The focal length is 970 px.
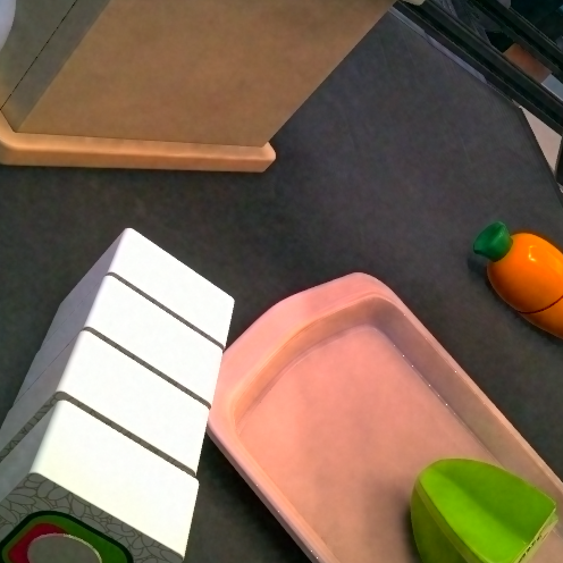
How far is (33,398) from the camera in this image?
224mm

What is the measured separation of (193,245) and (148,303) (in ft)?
0.343

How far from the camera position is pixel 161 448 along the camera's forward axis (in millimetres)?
216

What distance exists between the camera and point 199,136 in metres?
0.374

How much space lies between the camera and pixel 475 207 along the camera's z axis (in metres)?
0.574

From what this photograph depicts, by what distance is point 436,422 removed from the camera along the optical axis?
376 millimetres

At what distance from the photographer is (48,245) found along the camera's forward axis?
0.296m

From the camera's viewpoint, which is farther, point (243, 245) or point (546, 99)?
point (546, 99)

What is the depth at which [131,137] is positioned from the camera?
346 millimetres

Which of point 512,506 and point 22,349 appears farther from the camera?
point 512,506

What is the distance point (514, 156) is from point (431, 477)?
0.431 metres

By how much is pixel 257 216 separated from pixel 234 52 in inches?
3.03

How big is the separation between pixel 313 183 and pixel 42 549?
0.274 metres

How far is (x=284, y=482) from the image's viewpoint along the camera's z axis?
29.3 cm

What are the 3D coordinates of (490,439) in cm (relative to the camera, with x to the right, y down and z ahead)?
(8.4, 6.3, 38.8)

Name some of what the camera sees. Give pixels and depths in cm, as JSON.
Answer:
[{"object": "green starfruit", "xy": [461, 503], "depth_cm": 30.4}, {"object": "orange toy carrot", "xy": [532, 268], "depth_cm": 48.9}]

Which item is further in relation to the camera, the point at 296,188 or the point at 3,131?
the point at 296,188

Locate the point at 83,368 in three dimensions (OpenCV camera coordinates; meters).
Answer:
(-0.044, 0.019, 0.216)
